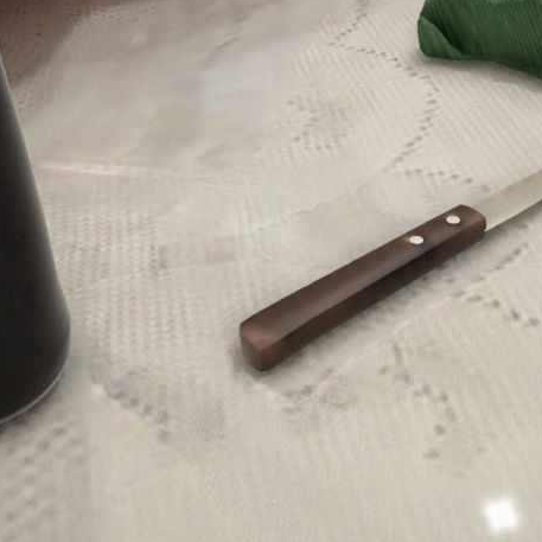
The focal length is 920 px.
Question: The paring knife at (299, 330) vs point (44, 178): is the first one farther from the camera?
Answer: No.

Question: What's the distance from my viewpoint to point (248, 151)? Answer in centimetres.
Answer: Roughly 39.6 centimeters.

Question: Work out how far the paring knife at (299, 330) is from point (454, 381). Answer in centimetres.
Answer: Roughly 4.9 centimeters.

